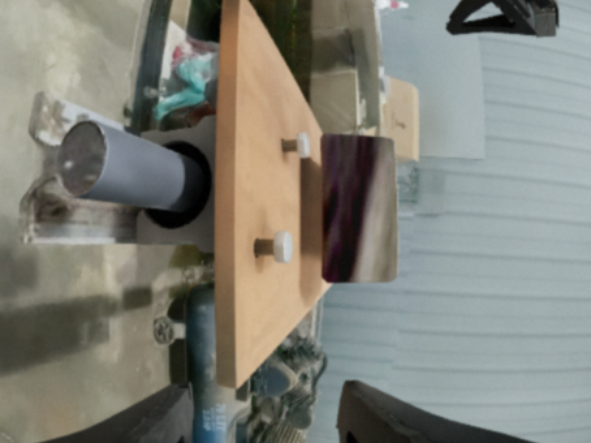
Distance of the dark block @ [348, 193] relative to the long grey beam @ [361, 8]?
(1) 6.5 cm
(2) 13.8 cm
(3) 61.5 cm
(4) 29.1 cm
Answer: (3) 61.5 cm
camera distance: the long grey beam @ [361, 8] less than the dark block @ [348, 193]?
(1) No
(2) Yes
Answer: (1) No
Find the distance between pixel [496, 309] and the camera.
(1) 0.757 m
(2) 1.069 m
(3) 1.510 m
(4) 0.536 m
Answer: (3) 1.510 m
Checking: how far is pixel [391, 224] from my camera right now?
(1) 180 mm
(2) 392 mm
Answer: (1) 180 mm
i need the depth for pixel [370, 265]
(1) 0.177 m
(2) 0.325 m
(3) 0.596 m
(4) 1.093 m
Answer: (1) 0.177 m
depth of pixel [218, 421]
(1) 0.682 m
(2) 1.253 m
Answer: (2) 1.253 m
